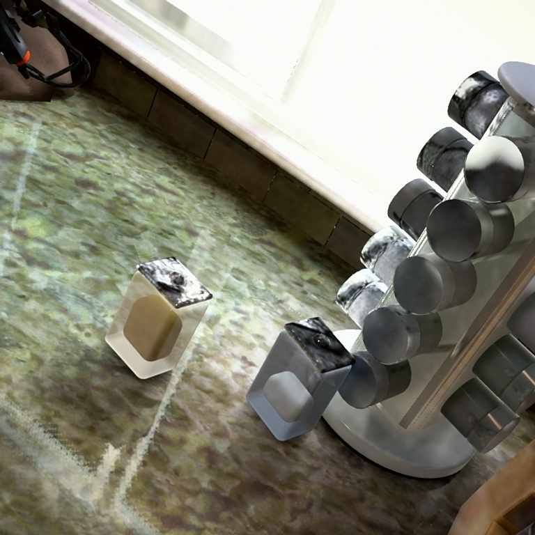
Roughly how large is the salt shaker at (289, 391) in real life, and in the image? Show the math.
Actual span ≈ 10.2 cm
Endpoints: (267, 426), (329, 328)
Apparent span = √((329 - 267)² + (426 - 328)²) = 116 px
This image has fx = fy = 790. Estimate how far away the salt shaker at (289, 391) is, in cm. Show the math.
Distance = focal length · actual span / apparent span = 790 · 10.2 / 116 = 69.5 cm
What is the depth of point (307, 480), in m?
0.67
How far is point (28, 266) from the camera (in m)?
0.74
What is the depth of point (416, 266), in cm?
61.8
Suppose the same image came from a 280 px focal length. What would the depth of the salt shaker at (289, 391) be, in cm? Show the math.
Distance = focal length · actual span / apparent span = 280 · 10.2 / 116 = 24.6 cm
